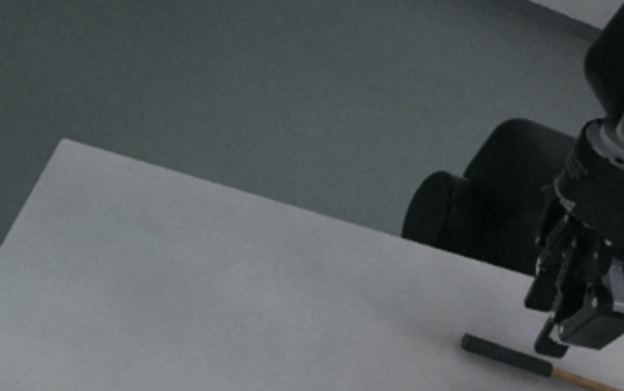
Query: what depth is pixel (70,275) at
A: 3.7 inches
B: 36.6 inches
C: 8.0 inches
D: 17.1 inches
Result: D
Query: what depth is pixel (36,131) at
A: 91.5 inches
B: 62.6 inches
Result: B
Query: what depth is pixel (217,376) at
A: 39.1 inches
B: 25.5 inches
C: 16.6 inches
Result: C
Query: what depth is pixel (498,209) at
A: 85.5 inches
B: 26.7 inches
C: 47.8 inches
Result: B
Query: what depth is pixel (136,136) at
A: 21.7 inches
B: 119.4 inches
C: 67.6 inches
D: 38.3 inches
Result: C
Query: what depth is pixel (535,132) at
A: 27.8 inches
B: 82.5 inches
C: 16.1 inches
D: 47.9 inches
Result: A
